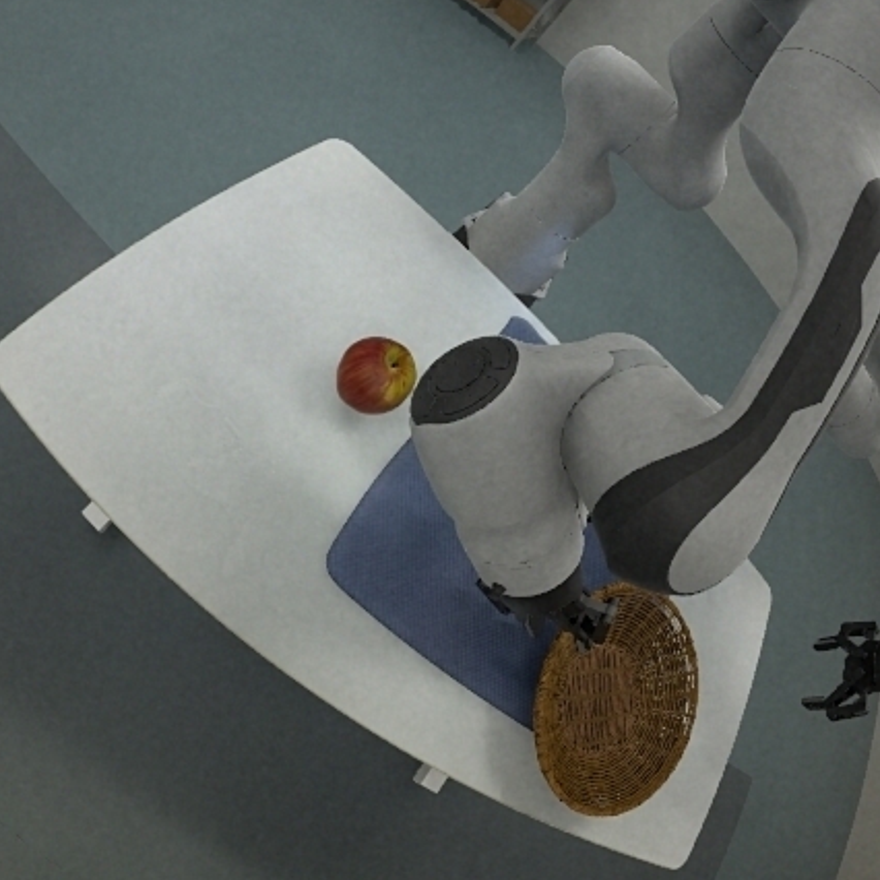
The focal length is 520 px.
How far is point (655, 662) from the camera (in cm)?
57.0
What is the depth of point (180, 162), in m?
1.395
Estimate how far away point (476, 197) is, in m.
2.009
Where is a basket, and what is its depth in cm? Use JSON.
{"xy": [583, 759], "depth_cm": 47.6}
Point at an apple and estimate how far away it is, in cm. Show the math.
Position in the image: (370, 385)
Edges: (337, 375), (416, 375)
Apparent size = 416 − 337 = 79 px
True size ≈ 7.5 cm
Depth = focal length × true size / apparent size = 520 × 7.5 / 79 = 49.4 cm
